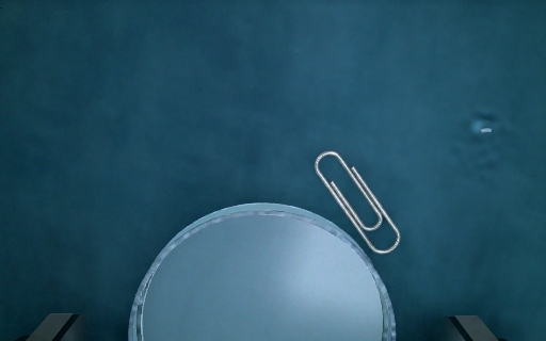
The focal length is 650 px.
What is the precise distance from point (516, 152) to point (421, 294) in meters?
0.04

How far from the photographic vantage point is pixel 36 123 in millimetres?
147

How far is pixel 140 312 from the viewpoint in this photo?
0.15m

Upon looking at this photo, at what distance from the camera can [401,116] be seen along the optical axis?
0.486 ft

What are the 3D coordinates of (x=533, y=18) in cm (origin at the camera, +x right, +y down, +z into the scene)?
(5.8, -3.4, 14.5)

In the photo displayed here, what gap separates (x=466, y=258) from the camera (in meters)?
0.15

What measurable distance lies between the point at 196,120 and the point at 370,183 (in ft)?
0.14

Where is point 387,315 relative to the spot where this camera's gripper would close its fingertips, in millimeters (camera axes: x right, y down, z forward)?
(29, -6, 5)

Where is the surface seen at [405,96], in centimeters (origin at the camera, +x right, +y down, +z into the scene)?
(3.0, -1.7, 14.7)

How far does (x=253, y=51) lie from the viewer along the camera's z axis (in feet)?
0.48

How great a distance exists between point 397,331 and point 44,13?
110mm

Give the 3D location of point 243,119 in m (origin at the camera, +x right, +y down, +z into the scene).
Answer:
(-0.007, -0.012, 0.148)

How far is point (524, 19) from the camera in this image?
14.5cm

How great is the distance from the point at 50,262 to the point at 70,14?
2.26 inches

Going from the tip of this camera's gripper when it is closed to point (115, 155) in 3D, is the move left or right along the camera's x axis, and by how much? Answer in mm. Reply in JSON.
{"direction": "left", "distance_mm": 34}

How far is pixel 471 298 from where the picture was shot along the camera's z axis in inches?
6.12

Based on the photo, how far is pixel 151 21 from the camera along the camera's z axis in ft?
0.47

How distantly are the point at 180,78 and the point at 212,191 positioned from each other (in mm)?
27

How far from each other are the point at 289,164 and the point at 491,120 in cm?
4.7

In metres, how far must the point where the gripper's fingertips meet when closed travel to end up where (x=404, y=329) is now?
0.04

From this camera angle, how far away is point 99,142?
0.486 ft
